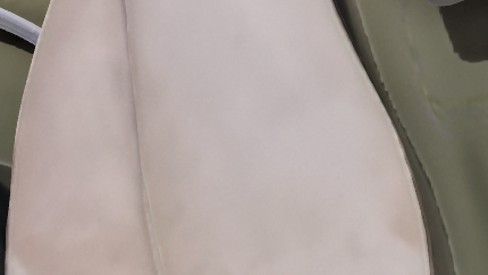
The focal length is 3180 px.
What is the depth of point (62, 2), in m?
0.916
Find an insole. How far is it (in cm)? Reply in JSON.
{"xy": [262, 115], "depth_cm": 88.1}
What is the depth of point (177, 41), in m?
0.892
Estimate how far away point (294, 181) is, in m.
0.875
